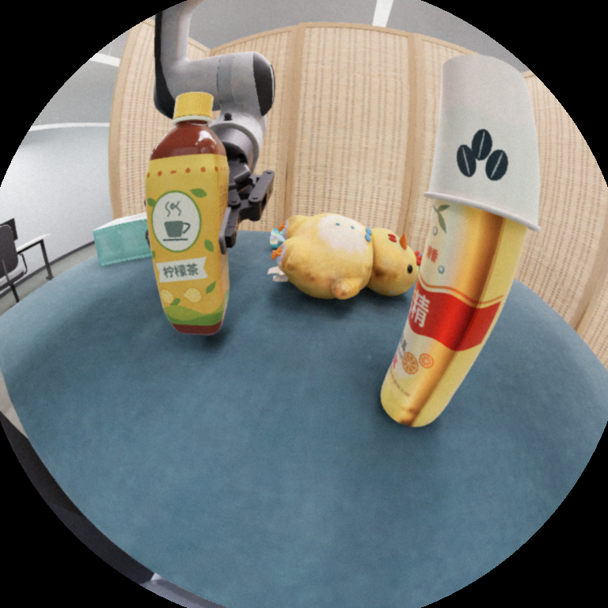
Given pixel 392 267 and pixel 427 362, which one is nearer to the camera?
pixel 427 362

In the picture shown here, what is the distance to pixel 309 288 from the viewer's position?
0.264m

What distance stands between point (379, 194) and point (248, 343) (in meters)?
0.797

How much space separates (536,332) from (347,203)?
759mm

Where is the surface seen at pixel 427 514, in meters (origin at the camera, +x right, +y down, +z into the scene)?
(0.079, 0.134, 0.082)

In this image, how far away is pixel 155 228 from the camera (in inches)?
5.18

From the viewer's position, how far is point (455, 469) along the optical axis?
106 millimetres

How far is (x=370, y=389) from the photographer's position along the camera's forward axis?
0.587 feet

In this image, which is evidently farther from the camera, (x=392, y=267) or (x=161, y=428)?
(x=392, y=267)

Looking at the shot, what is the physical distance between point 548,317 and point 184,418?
708 mm

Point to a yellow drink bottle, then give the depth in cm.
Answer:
(195, 172), 11.7 cm

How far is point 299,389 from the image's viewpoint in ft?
0.580

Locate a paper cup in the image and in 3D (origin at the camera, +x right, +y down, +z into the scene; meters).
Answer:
[477,176], at (0.072, -0.053, 0.063)

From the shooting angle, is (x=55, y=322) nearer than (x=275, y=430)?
No

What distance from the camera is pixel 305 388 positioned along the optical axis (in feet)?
0.586

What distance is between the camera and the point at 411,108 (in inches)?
21.92

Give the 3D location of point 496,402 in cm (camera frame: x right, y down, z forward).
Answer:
(19.5, 10.0, 15.2)

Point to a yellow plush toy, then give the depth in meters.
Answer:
(345, 257), 0.242 meters

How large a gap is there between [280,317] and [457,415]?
21.9cm

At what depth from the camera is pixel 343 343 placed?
23.1 cm
